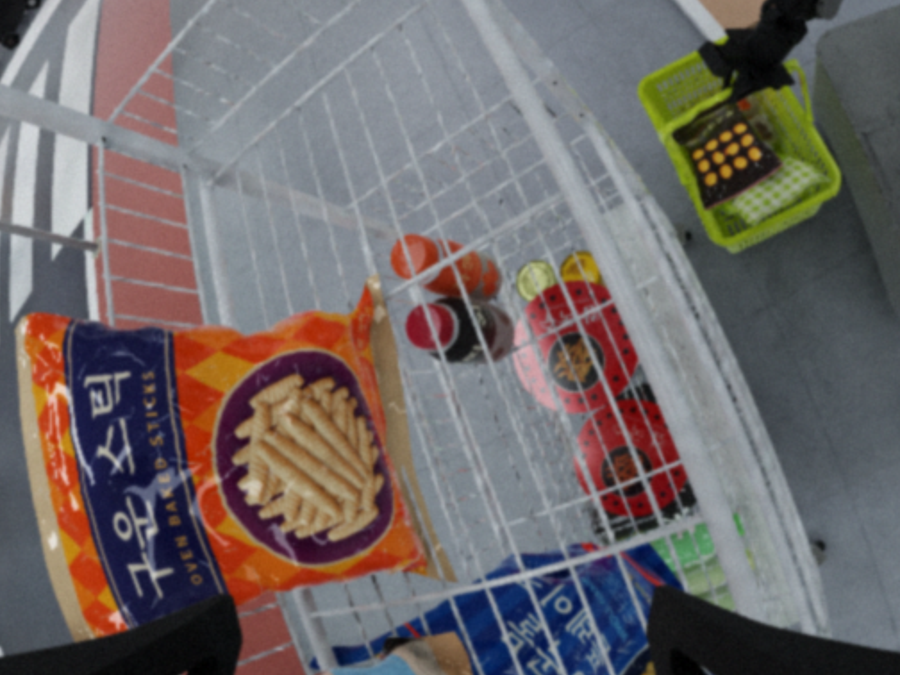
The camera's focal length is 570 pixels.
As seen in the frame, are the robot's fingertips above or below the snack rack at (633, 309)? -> In the frame, the robot's fingertips are below the snack rack at (633, 309).
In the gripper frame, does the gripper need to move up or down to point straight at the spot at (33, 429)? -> To aim directly at the spot at (33, 429), the end effector must shift, in its own frame, down.
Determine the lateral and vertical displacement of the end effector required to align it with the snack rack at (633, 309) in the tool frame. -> Aiming the tool tip at the snack rack without moving forward requires 8.0 centimeters right and 4.3 centimeters up.
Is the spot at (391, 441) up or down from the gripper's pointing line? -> In the gripper's frame, pointing straight at the spot at (391, 441) requires the gripper to move down.
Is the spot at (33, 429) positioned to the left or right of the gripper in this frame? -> For alignment with the spot at (33, 429), the direction of travel is left.
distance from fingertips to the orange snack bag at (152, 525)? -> The gap from the gripper tips to the orange snack bag at (152, 525) is around 16.1 centimeters.
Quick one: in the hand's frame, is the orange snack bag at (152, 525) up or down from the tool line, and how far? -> The gripper's vertical error to the orange snack bag at (152, 525), expressed in its own frame, is 4.3 centimeters down.
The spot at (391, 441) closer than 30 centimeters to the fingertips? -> yes
